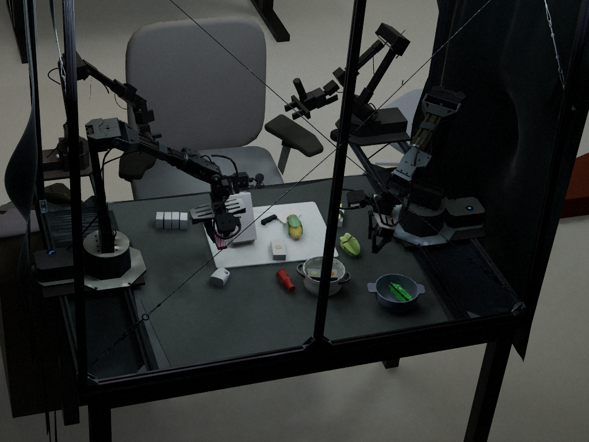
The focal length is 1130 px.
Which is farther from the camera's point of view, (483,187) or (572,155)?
(483,187)

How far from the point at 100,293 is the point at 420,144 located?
0.94 metres

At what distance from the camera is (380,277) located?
3101 mm

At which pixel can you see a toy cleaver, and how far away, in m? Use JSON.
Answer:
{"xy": [279, 216], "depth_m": 3.360}

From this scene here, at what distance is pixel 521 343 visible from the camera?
3180mm

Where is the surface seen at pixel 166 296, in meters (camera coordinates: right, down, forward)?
(-0.344, 0.203, 3.051)

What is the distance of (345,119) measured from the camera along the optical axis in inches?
98.44

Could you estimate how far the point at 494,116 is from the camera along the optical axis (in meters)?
3.30

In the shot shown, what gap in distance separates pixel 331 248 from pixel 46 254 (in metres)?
0.81

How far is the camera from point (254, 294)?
10.125 ft

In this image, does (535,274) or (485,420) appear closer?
(535,274)

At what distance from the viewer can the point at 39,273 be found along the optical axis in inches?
117.90

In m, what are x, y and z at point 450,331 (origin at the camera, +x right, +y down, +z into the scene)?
(0.415, 0.294, 3.028)

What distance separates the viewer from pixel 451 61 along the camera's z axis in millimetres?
3336

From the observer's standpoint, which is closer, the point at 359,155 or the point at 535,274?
the point at 535,274

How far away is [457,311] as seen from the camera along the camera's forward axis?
3.09 metres

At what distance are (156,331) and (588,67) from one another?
4.137ft

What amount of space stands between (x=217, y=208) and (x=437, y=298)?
0.66 m
